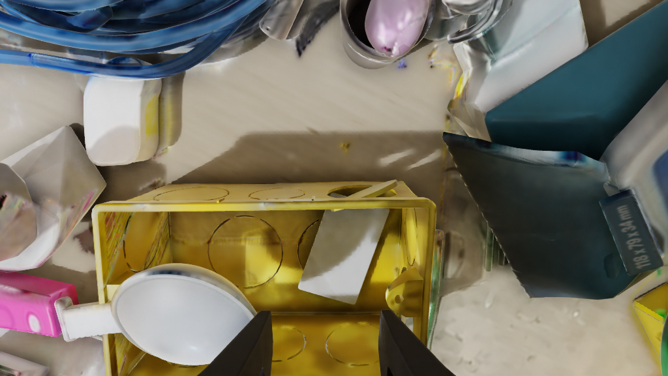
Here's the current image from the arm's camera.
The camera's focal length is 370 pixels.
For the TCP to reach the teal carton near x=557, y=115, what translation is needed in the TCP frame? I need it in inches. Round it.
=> Right: 3 inches, up: 2 inches, forward: 1 inch
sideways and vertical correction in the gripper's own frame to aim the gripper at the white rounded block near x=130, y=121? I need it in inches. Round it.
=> Left: 3 inches, up: 2 inches
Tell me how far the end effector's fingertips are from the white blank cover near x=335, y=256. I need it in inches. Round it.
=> 2 inches
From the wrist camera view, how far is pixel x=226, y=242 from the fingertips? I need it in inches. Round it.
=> 3 inches
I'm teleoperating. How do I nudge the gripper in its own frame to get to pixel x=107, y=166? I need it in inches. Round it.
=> Left: 4 inches, up: 1 inch, forward: 2 inches
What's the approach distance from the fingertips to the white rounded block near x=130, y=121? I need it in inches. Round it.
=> 2 inches
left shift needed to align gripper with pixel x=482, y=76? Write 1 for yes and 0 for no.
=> 0
